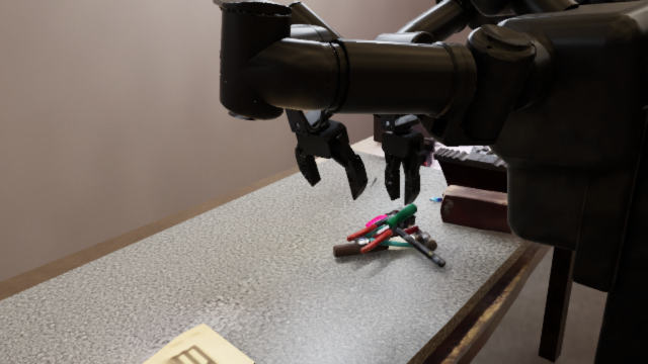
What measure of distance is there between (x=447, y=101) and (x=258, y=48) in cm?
23.1

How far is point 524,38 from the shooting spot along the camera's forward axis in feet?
2.19

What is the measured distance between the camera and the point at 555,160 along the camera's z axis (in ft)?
2.55

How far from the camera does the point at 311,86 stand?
56.9 cm

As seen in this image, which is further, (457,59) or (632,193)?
(632,193)

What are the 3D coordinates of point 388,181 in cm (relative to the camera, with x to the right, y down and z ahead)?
(15.1, -0.1, 126.3)

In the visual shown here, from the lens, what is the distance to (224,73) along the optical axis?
1.953ft

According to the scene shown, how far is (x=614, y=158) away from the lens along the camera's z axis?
2.374ft

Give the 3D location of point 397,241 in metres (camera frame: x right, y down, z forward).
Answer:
(0.168, 0.135, 1.233)

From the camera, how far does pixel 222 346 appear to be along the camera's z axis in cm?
91.8

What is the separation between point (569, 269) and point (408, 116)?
4.254 ft

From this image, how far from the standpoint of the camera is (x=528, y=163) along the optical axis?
2.692ft

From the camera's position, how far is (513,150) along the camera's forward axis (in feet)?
2.66

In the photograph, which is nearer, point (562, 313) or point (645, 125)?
point (645, 125)

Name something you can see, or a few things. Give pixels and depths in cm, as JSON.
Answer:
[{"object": "dark grey rod", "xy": [425, 252], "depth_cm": 118.5}]

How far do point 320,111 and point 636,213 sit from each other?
521mm

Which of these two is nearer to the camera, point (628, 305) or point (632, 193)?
point (632, 193)

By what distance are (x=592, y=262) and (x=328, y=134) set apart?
0.47 metres
